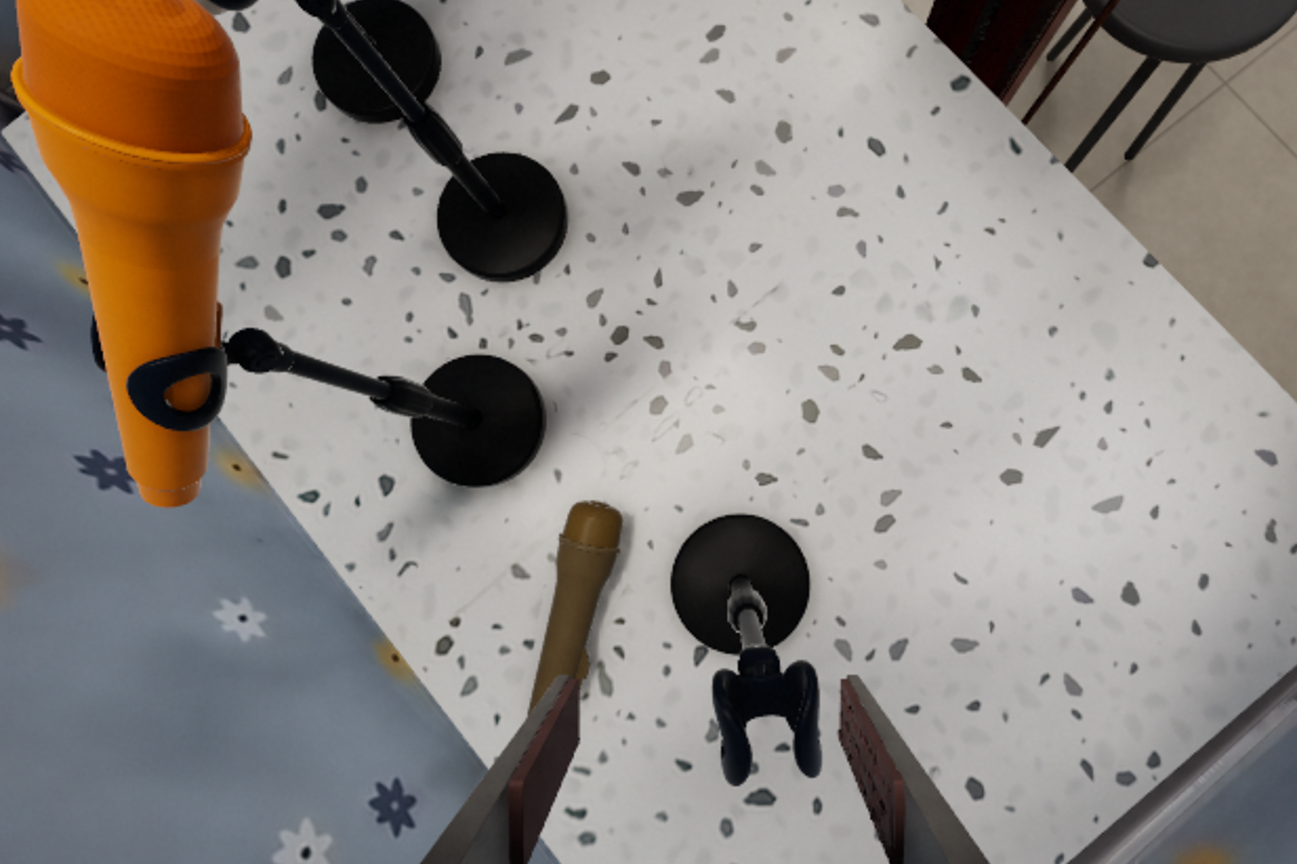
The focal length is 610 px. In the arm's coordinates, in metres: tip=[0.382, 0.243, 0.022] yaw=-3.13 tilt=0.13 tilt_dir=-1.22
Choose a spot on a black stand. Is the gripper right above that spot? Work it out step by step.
Black stand: pixel (759, 568)
Where the gripper would land: (712, 680)
Error right in the image ≈ 0.025 m
Error up in the image ≈ 0.011 m
Image right, in the arm's axes = (cos(yaw), sin(yaw)) = (cos(-3.13), sin(-3.13)) = (-1.000, -0.012)
Image up, in the arm's axes = (-sin(yaw), cos(yaw)) = (0.012, -1.000)
Move = error right × image right + error up × image up = 0.025 × (-1.000, -0.012) + 0.011 × (0.012, -1.000) = (-0.025, -0.011) m
New position = tip + move = (0.382, 0.243) + (-0.025, -0.011) = (0.357, 0.232) m
Distance to move = √((-0.025)² + (-0.011)²) = 0.027 m
Lined up (within 0.02 m)? 0.027 ≥ 0.02, so no
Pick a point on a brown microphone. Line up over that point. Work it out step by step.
Brown microphone: pixel (589, 543)
Where the gripper would land: (712, 680)
Error right in the image ≈ -0.105 m
Error up in the image ≈ 0.032 m
Image right, in the arm's axes = (cos(yaw), sin(yaw)) = (cos(-3.13), sin(-3.13)) = (-1.000, -0.012)
Image up, in the arm's axes = (-sin(yaw), cos(yaw)) = (0.012, -1.000)
Move = error right × image right + error up × image up = -0.105 × (-1.000, -0.012) + 0.032 × (0.012, -1.000) = (0.105, -0.031) m
New position = tip + move = (0.382, 0.243) + (0.105, -0.031) = (0.487, 0.212) m
Distance to move = √(0.105² + (-0.031)²) = 0.109 m
Lined up before the move (within 0.02 m)? 0.109 ≥ 0.02, so no
